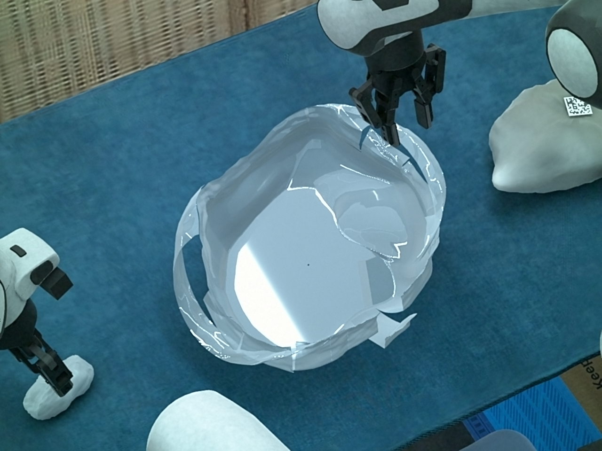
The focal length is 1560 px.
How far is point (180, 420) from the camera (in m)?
1.450
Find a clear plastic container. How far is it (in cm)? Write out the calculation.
Position in the image: (342, 221)
Opposite edges: (181, 216), (431, 256)
Apparent size = sqrt((431 - 181)**2 + (256 - 216)**2) = 253 px
Physical size ~ 30.7 cm
Distance = focal length * physical size / apparent size = 1560 * 30.7 / 253 = 189.3 cm
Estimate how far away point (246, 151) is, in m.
2.141
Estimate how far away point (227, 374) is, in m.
1.932
